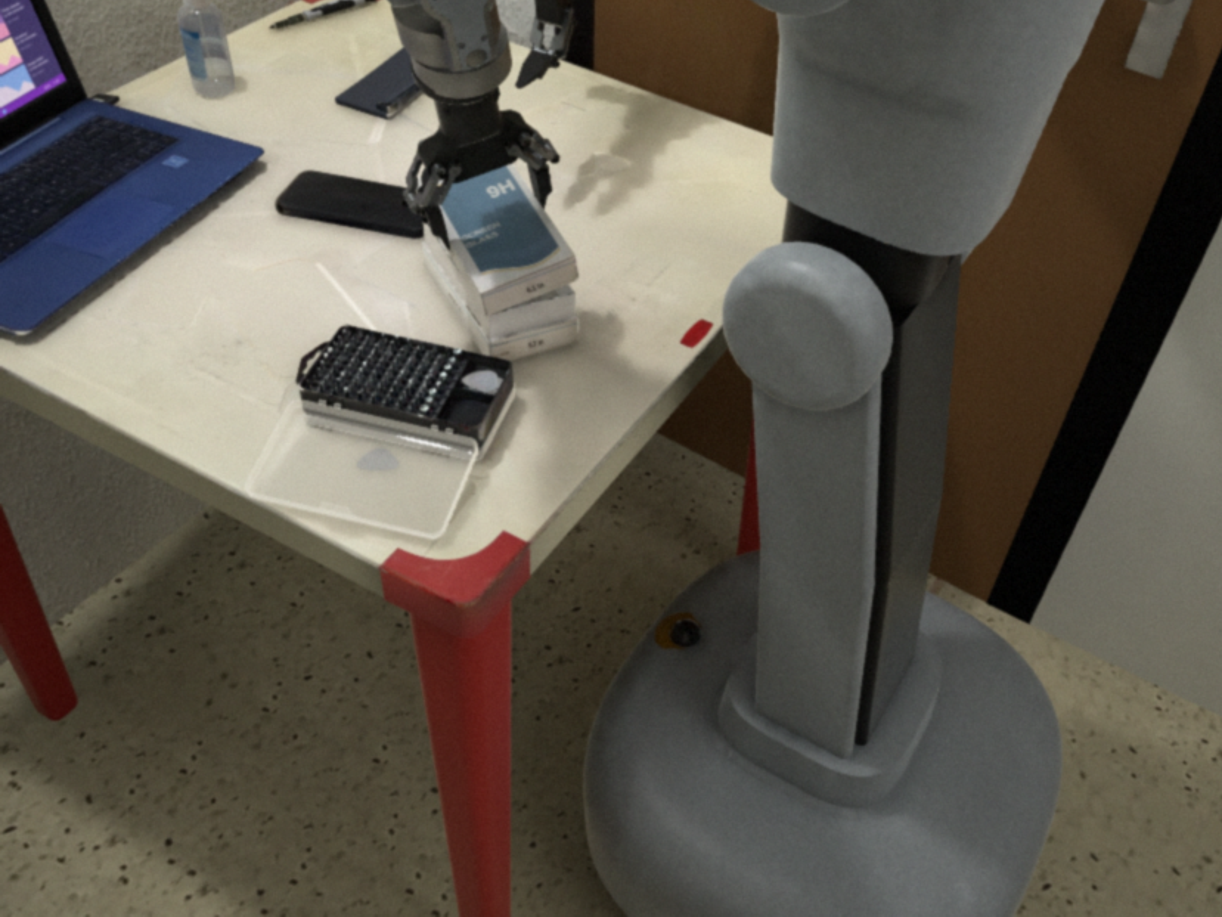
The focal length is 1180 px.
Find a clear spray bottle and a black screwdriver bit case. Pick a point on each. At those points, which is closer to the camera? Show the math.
Clear spray bottle: at (204, 65), depth ≈ 131.3 cm
Black screwdriver bit case: at (363, 461), depth ≈ 96.2 cm
Depths: 96.2 < 131.3
Closer: black screwdriver bit case
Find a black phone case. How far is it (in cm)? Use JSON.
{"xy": [351, 201], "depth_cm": 121.3}
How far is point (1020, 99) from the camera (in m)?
0.800
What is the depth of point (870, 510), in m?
1.065
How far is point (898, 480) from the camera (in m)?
1.078
